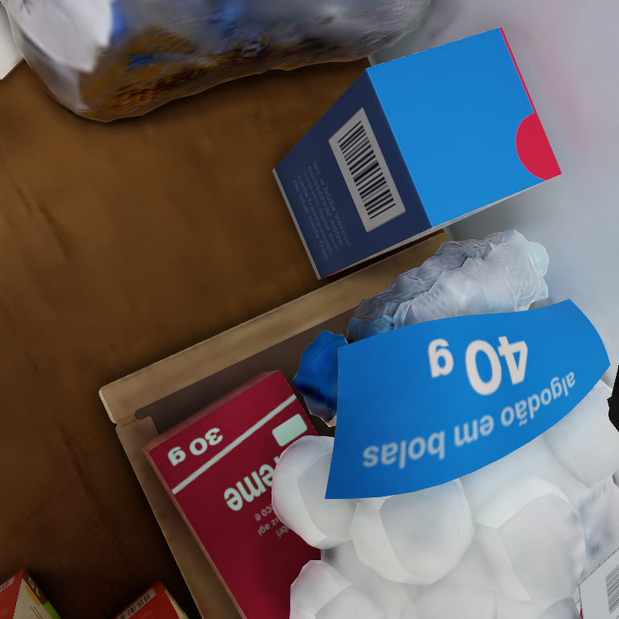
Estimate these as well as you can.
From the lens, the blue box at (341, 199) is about 25.8 centimetres away.
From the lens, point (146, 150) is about 29.1 centimetres away.
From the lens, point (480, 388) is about 17.8 centimetres away.
